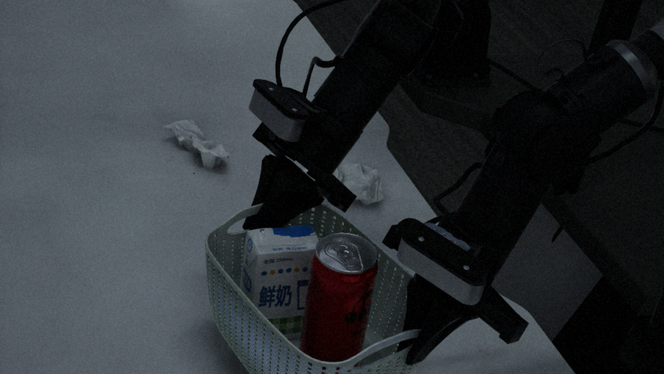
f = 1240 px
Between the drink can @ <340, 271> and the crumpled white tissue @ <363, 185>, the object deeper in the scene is the crumpled white tissue.
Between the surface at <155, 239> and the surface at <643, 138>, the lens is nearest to the surface at <155, 239>.
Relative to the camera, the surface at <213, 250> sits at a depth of 116 centimeters.
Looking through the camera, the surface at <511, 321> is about 102 centimeters away.
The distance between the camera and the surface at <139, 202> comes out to 139 centimeters.
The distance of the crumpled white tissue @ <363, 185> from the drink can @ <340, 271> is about 45 centimeters.
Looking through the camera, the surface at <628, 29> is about 141 centimeters away.
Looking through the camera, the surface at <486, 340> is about 129 centimeters away.
